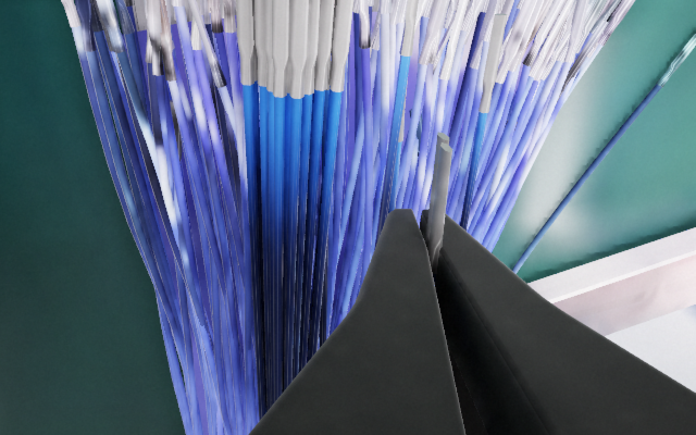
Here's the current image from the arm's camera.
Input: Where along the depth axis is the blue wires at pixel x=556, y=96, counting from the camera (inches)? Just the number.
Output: 4.9
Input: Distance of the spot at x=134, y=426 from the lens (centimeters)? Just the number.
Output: 15.8
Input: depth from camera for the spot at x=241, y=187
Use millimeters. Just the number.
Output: 110
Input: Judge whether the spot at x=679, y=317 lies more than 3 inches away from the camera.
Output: Yes
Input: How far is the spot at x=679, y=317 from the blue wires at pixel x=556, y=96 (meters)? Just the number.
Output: 0.099
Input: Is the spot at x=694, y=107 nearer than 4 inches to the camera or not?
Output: No
